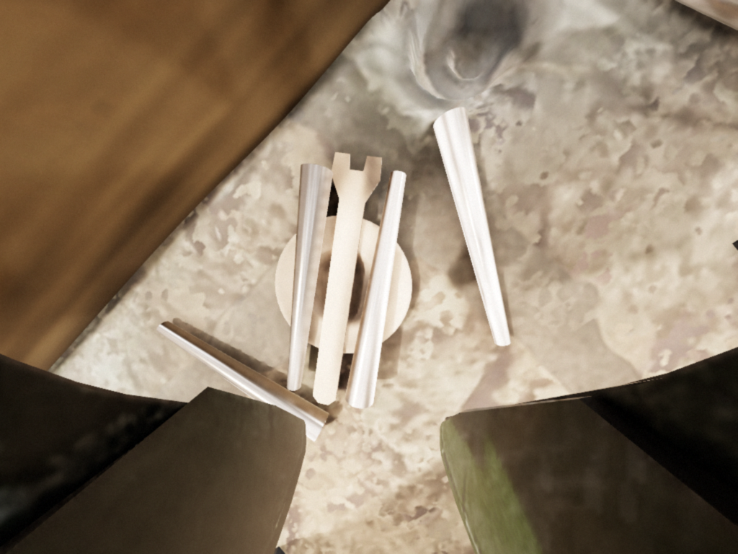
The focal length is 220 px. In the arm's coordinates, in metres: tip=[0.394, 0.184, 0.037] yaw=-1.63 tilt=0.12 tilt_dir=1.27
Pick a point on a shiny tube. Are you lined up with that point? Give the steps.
Shiny tube: at (370, 356)
Where the gripper would land: (383, 330)
Offset right in the image ≈ -0.009 m
Offset up in the image ≈ -0.015 m
Image right, in the arm's axes = (cos(yaw), sin(yaw)) = (cos(-1.63), sin(-1.63)) = (-0.059, -0.998)
Image up, in the arm's axes = (-sin(yaw), cos(yaw)) = (0.998, -0.059)
Move = offset right × image right + offset up × image up = -0.009 × (-0.059, -0.998) + (-0.015) × (0.998, -0.059) = (-0.014, 0.010) m
Goal = tip + move = (0.394, 0.184) + (-0.014, 0.010) = (0.380, 0.194) m
Length of the move = √((-0.014)² + 0.010²) = 0.017 m
Lined up (within 0.02 m)? 0.017 < 0.02, so yes
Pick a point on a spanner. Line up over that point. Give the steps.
Spanner: at (351, 192)
Where the gripper would land: (383, 330)
Offset right in the image ≈ -0.023 m
Offset up in the image ≈ 0.095 m
Image right, in the arm's axes = (cos(yaw), sin(yaw)) = (cos(-1.63), sin(-1.63)) = (-0.059, -0.998)
Image up, in the arm's axes = (-sin(yaw), cos(yaw)) = (0.998, -0.059)
Move = offset right × image right + offset up × image up = -0.023 × (-0.059, -0.998) + 0.095 × (0.998, -0.059) = (0.096, 0.017) m
Goal = tip + move = (0.394, 0.184) + (0.096, 0.017) = (0.490, 0.201) m
Length of the move = √(0.096² + 0.017²) = 0.097 m
Already lined up (within 0.02 m)? 0.097 ≥ 0.02, so no
